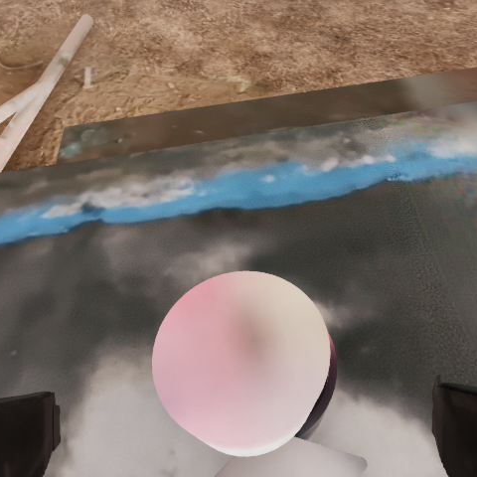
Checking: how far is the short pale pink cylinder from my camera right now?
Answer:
That's 111 millimeters.
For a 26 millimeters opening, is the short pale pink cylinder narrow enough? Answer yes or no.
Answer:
No
